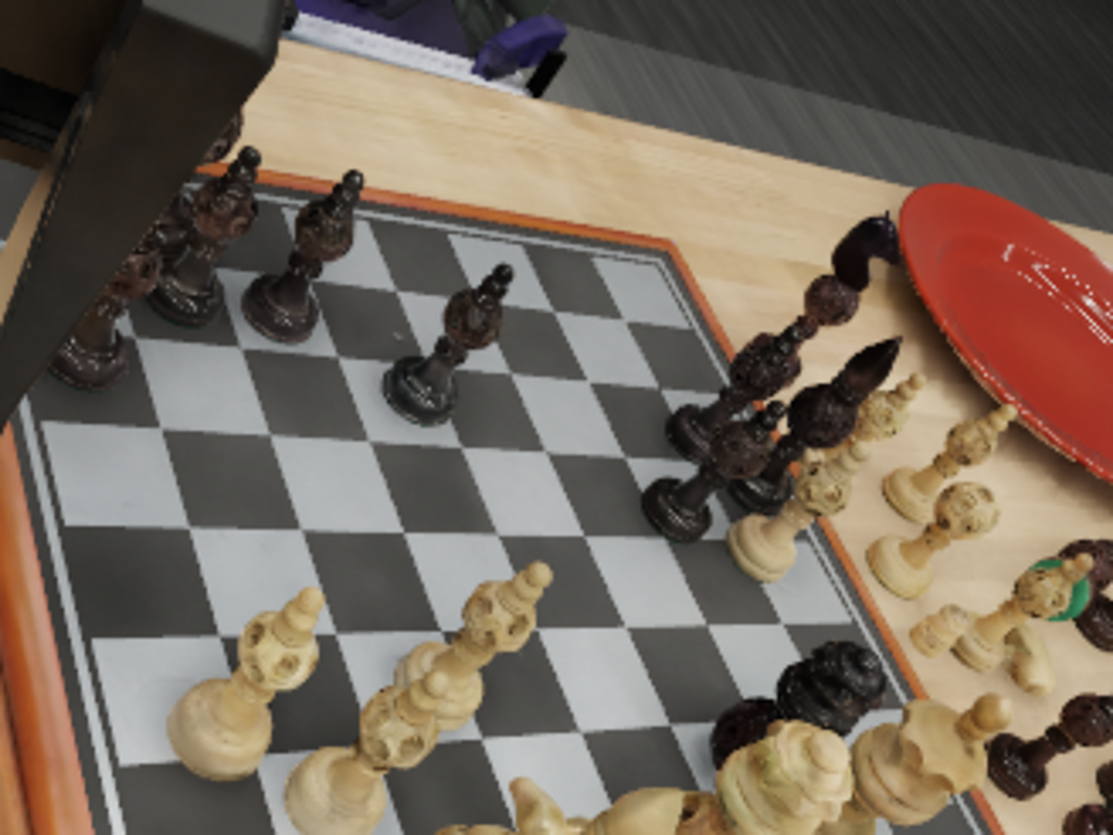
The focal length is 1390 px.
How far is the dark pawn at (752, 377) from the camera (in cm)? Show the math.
Actual span ≈ 6.8 cm
Opposite edges: (675, 448), (802, 332)
Apparent span = √((802 − 675)² + (448 − 332)²) = 172 px
Distance from the camera = focal length × actual span ÷ apparent span = 1390 × 6.8 ÷ 172 = 55.0 cm
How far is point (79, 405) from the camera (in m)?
0.437
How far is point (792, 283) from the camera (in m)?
0.740
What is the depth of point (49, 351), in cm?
23.3
